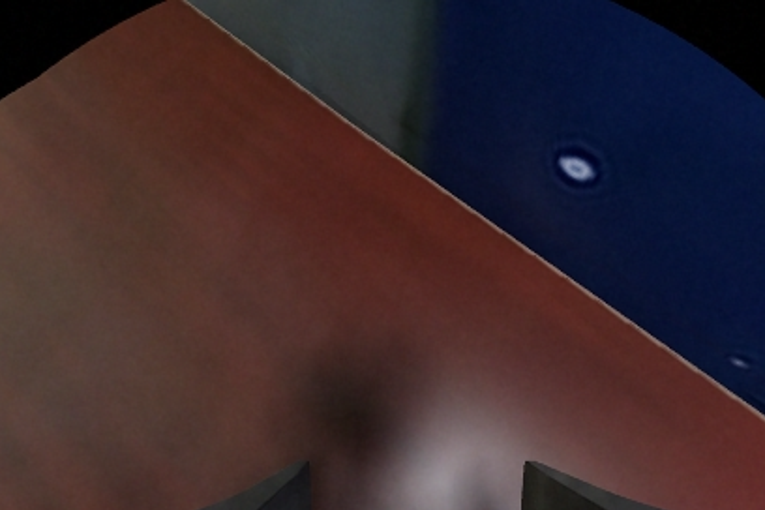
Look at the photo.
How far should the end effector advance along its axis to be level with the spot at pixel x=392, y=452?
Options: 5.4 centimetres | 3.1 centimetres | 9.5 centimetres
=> 5.4 centimetres
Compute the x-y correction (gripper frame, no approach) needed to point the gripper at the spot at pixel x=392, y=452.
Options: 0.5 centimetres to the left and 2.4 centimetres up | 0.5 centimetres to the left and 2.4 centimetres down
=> 0.5 centimetres to the left and 2.4 centimetres down
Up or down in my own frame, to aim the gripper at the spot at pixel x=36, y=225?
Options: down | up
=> up
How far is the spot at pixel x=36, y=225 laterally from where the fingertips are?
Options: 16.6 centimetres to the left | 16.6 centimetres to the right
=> 16.6 centimetres to the left
